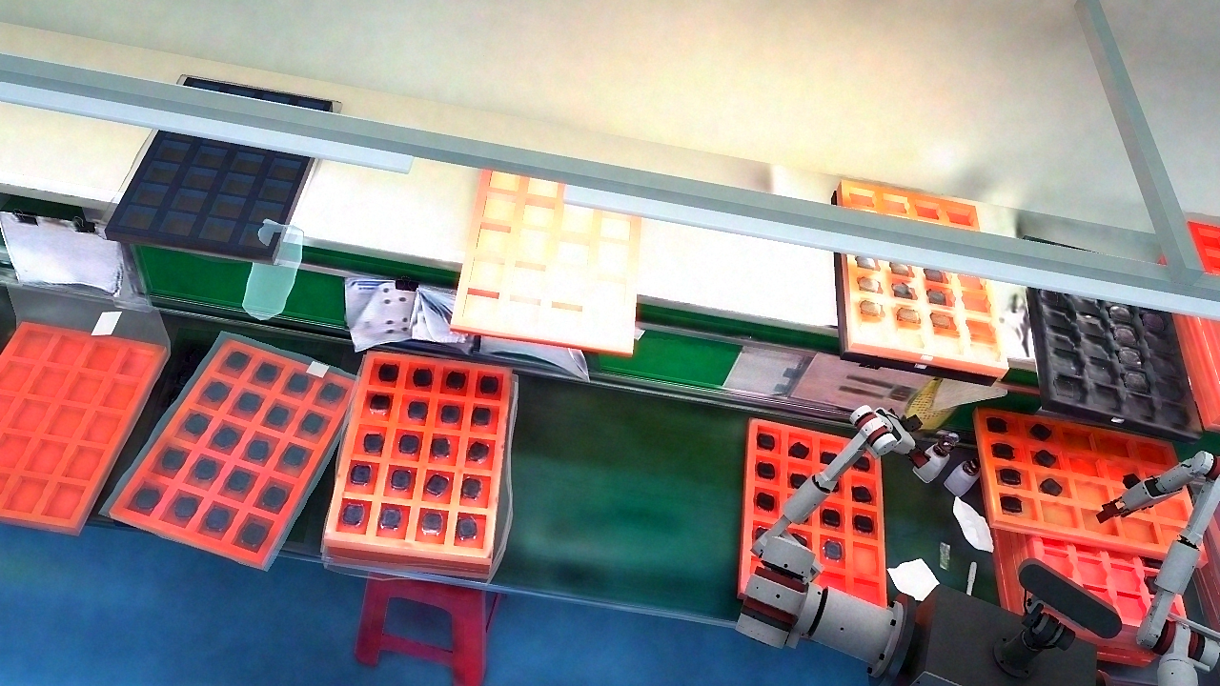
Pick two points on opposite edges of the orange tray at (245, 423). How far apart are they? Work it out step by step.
Actual span ≈ 51.7 cm
Edges: (182, 543), (290, 351)
Apparent span = √((290 − 182)² + (543 − 351)²) = 220 px
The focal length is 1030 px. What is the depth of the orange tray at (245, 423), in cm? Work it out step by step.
Distance from the camera = focal length × actual span / apparent span = 1030 × 51.7 / 220 = 242.1 cm
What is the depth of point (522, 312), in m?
2.084
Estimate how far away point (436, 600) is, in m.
2.564
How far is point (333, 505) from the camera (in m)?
2.150
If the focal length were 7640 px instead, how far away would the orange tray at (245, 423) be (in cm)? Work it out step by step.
Distance from the camera = focal length × actual span / apparent span = 7640 × 51.7 / 220 = 1795.4 cm
